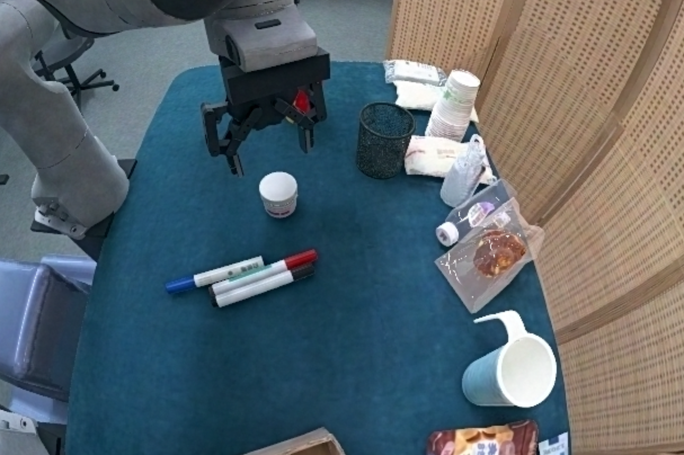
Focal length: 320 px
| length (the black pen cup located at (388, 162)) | 129 millimeters |
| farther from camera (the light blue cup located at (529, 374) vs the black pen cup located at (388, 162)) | the black pen cup |
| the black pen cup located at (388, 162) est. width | 79 millimeters |
